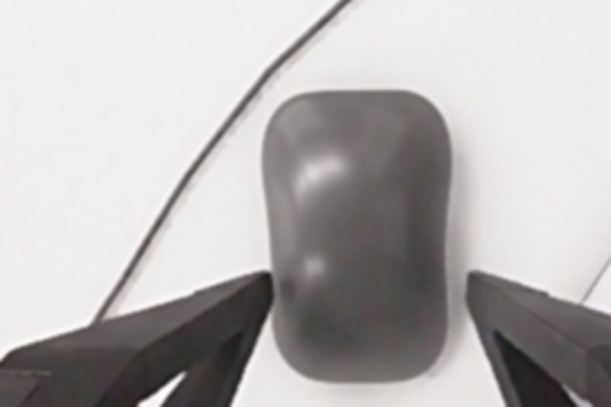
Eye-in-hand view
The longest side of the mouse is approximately 10.0 centimeters.
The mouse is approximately 5.7 centimeters in width.
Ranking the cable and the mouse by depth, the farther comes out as the cable.
